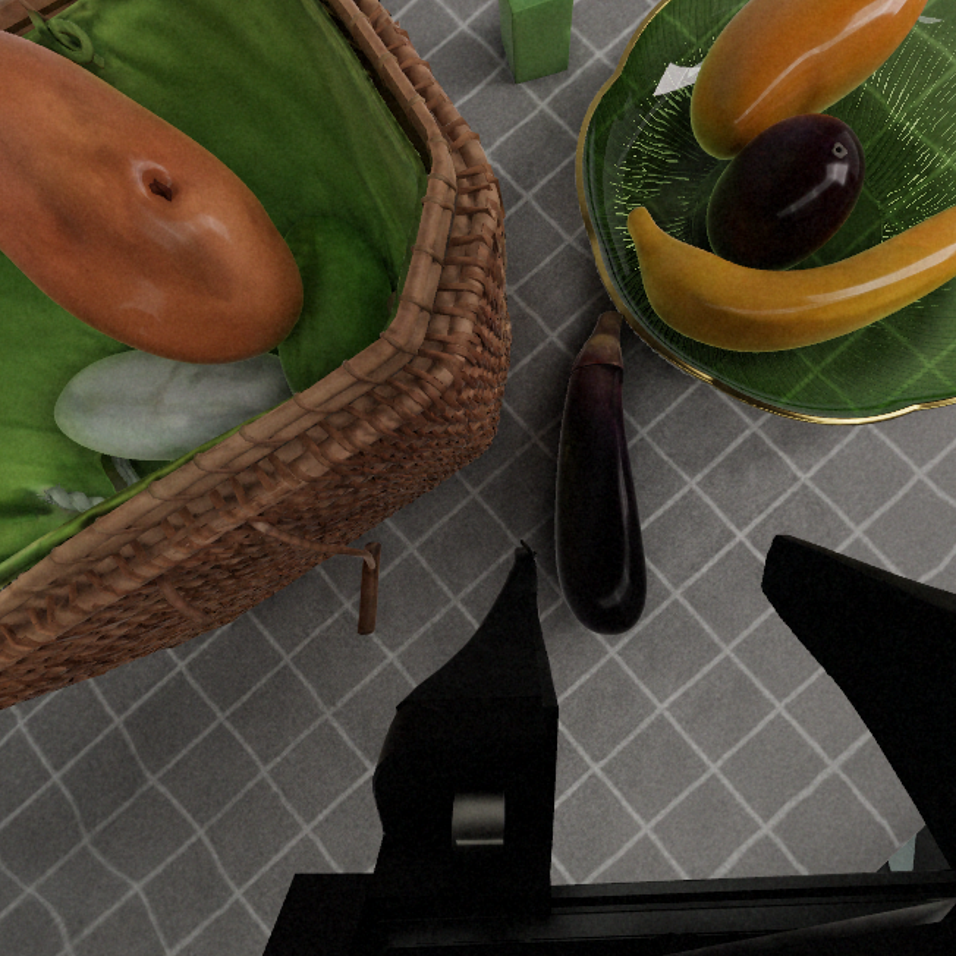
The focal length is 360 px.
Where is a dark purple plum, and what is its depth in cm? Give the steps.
Location: (766, 194)
Edge pixels: (741, 149), (830, 238)
Span in pixels = sqrt((830 - 741)^2 + (238 - 149)^2) = 126 px
Actual span: about 5.9 cm
Depth = focal length * actual span / span in pixels = 360 * 5.9 / 126 = 16.9 cm
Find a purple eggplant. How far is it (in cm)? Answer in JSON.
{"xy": [613, 537], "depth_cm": 16.0}
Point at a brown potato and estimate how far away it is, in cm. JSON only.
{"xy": [43, 167], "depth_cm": 8.9}
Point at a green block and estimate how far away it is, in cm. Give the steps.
Location: (544, 16)
Edge pixels: (500, 23), (573, 2)
Span in pixels = sqrt((573 - 500)^2 + (23 - 2)^2) = 76 px
Actual span: about 4.5 cm
Depth = focal length * actual span / span in pixels = 360 * 4.5 / 76 = 21.3 cm
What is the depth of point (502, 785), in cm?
4.3
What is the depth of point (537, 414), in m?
0.211
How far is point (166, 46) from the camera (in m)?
0.117
